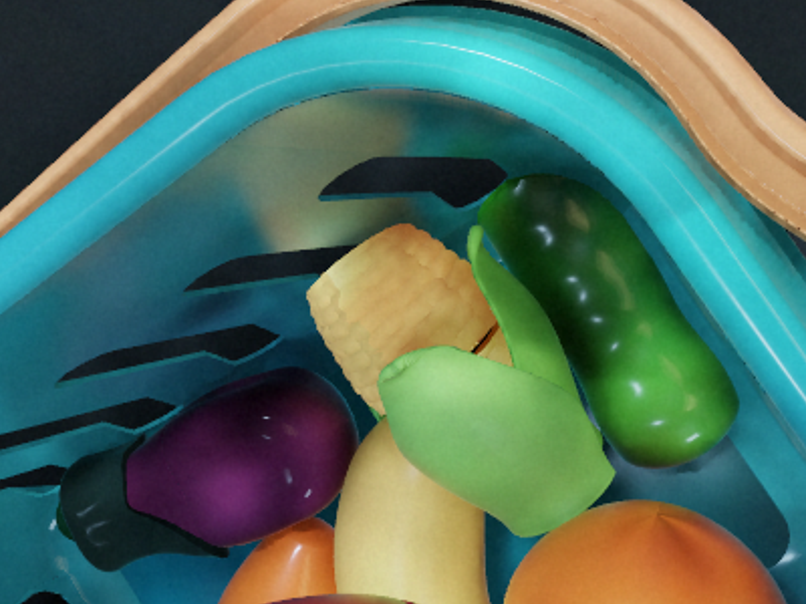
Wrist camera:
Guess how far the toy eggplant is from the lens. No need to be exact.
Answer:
That's 11 in.
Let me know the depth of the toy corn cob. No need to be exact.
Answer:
The depth is 10 in.
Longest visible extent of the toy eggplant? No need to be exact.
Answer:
Around 3 in, longest side.
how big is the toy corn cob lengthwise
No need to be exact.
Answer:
I'd guess 3 in.
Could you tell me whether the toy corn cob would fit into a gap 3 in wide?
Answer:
yes
